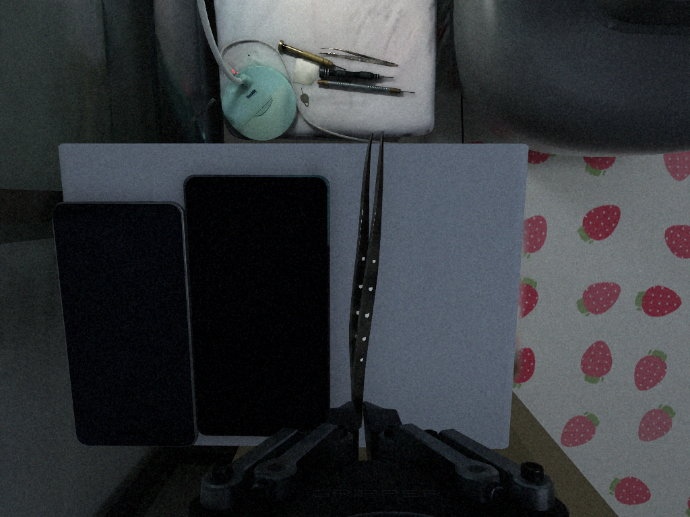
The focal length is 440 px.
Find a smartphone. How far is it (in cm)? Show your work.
Position in the image: (122, 346)
Opposite edges: (117, 201), (131, 446)
Apparent size = √((131 - 117)² + (446 - 201)²) = 245 px
Real size ≈ 15.2 cm
Depth = focal length · real size / apparent size = 440 · 15.2 / 245 = 27.3 cm
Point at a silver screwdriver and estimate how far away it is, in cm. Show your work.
Position in the image: (334, 84)
Opposite edges: (317, 81), (415, 92)
Apparent size = √((415 - 317)² + (92 - 81)²) = 99 px
Real size ≈ 16.4 cm
Depth = focal length · real size / apparent size = 440 · 16.4 / 99 = 72.9 cm
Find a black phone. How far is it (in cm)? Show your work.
Position in the image: (273, 244)
Opposite edges: (256, 175), (256, 436)
Apparent size = 436 - 175 = 261 px
Real size ≈ 15.9 cm
Depth = focal length · real size / apparent size = 440 · 15.9 / 261 = 26.8 cm
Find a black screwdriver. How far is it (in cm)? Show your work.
Position in the image: (341, 73)
Opposite edges: (319, 72), (379, 74)
Apparent size = √((379 - 319)² + (74 - 72)²) = 60 px
Real size ≈ 9.9 cm
Depth = focal length · real size / apparent size = 440 · 9.9 / 60 = 72.6 cm
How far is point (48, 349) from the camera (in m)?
0.658
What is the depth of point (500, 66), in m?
0.648
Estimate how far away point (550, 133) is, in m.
0.683
